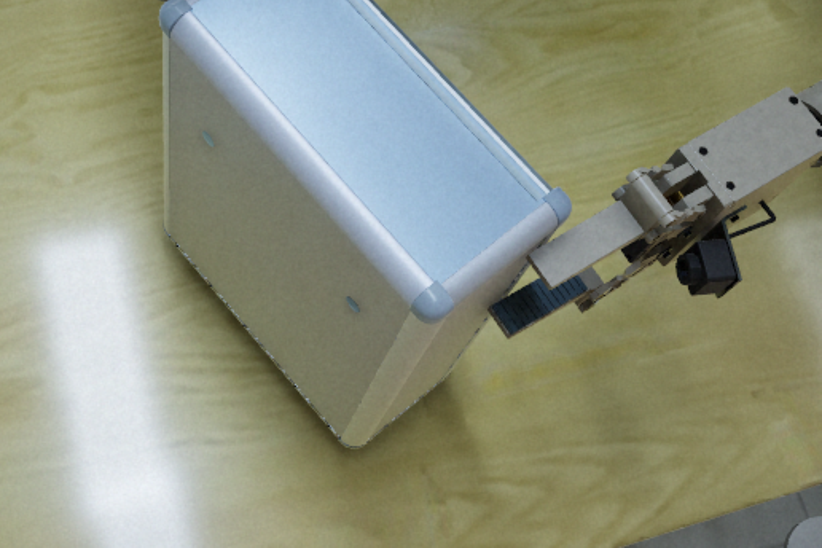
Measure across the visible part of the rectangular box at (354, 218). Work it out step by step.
Physical size ≈ 24.9 cm
Edges: (159, 20), (474, 340)
Apparent size = √((474 - 159)² + (340 - 20)²) = 449 px
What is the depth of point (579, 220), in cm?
92.3
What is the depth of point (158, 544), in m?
0.788
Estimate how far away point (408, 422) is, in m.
0.843
